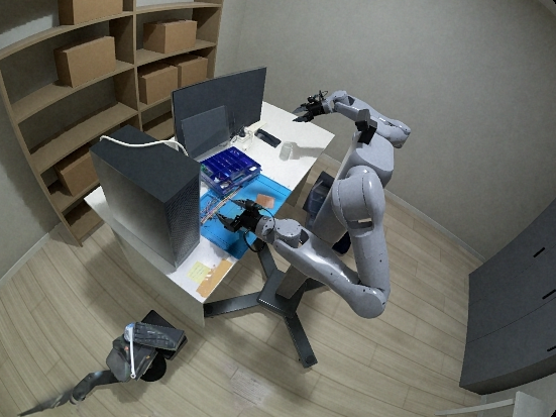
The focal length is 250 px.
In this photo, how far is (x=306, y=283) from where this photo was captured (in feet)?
5.381

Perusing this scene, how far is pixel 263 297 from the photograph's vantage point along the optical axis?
1479mm

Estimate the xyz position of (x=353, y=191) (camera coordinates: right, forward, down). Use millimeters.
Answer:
(179, 566, -40)

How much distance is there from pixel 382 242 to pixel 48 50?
185.4cm

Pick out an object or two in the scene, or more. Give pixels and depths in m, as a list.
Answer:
- black computer tower (161, 182): 0.573 m
- grey translucent panel (211, 140): 1.124 m

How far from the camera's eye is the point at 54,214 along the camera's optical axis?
1373 mm

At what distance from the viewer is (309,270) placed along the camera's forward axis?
0.682 m

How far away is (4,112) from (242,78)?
1427 millimetres

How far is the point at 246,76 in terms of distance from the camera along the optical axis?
3.818 ft

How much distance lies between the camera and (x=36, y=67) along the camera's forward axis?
74.0 centimetres

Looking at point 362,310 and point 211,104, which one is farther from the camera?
point 211,104

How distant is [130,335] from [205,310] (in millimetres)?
592

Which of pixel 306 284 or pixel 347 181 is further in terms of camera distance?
pixel 306 284

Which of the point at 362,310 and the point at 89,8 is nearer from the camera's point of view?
the point at 362,310

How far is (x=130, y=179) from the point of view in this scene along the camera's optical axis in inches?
21.80

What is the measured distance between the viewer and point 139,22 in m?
1.207

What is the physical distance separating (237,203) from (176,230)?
271mm

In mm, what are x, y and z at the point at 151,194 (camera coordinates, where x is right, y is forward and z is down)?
(-304, 542, -34)
